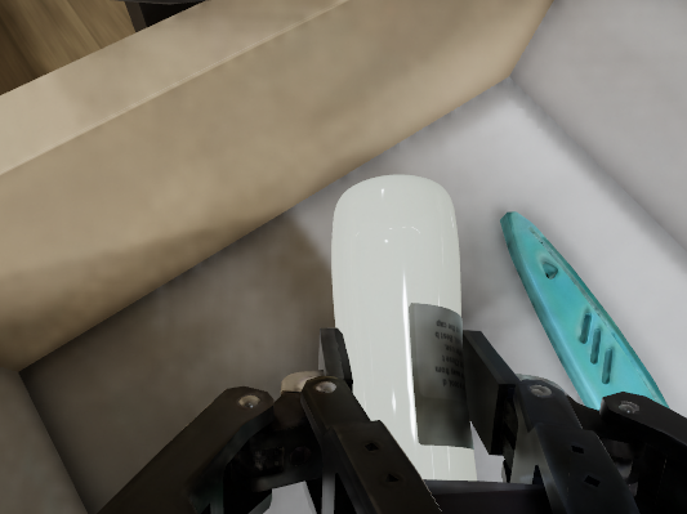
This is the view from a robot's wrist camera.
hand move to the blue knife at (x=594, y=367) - 0.075 m to the right, 0.011 m down and 0.011 m forward
